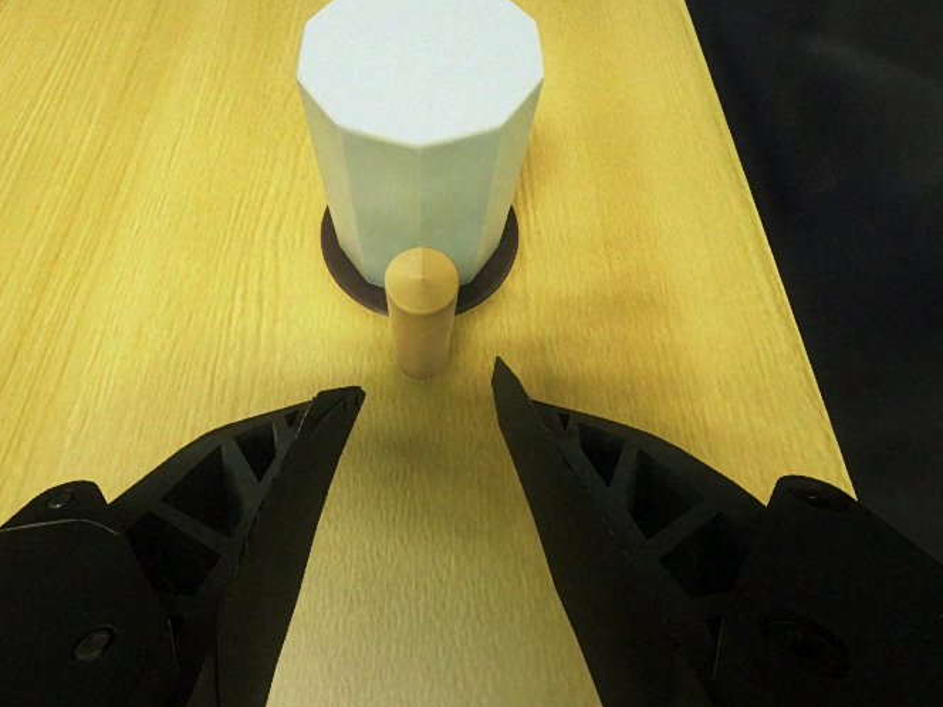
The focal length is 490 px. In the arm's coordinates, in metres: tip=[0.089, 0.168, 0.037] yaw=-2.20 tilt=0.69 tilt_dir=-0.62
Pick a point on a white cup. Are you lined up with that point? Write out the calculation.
White cup: at (398, 92)
Going straight down, the gripper lands at: (421, 439)
Offset right in the image ≈ -0.006 m
Offset up in the image ≈ 0.085 m
Image right, in the arm's axes = (cos(yaw), sin(yaw)) = (cos(-2.20), sin(-2.20)) = (-0.589, -0.808)
Image up, in the arm's axes = (-sin(yaw), cos(yaw)) = (0.808, -0.589)
Move = offset right * image right + offset up * image up = -0.006 * (-0.589, -0.808) + 0.085 * (0.808, -0.589) = (0.072, -0.045) m
Target = tip + move = (0.089, 0.168) + (0.072, -0.045) = (0.161, 0.123) m
Length of the move = sqrt(0.072^2 + (-0.045)^2) = 0.085 m
Lined up (within 0.02 m)? 0.085 >= 0.02, so no
